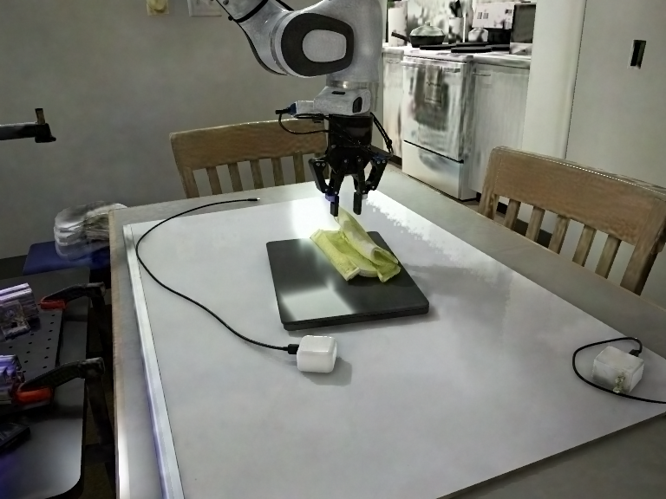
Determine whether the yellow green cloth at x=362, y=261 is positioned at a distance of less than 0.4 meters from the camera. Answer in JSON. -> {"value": false}
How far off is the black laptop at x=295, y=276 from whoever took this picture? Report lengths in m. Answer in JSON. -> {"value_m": 0.90}
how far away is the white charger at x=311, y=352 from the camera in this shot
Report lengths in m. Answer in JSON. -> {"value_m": 0.67}
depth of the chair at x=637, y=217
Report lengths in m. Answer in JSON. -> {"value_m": 0.93}
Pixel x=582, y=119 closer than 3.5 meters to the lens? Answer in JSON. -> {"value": true}
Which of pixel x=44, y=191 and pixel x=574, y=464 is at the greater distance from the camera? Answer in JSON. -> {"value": "pixel x=44, y=191"}
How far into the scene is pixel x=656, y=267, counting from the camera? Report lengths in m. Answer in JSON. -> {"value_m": 2.23}
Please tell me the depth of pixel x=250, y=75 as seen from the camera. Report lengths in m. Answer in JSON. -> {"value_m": 2.15}
